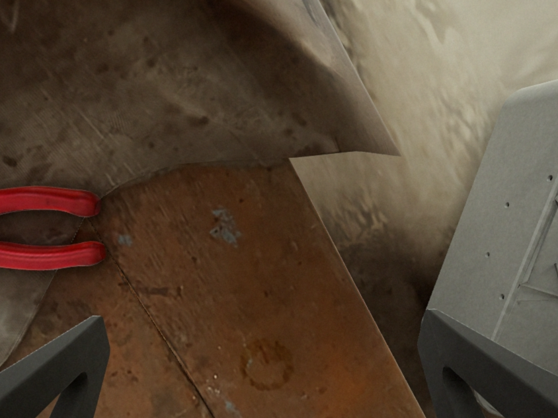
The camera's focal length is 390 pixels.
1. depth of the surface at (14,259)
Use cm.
28.0 cm.
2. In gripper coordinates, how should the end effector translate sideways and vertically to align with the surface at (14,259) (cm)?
Left 17.5 cm, then down 7.7 cm.
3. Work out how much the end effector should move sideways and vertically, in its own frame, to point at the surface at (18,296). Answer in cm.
Left 18.7 cm, then down 11.7 cm.
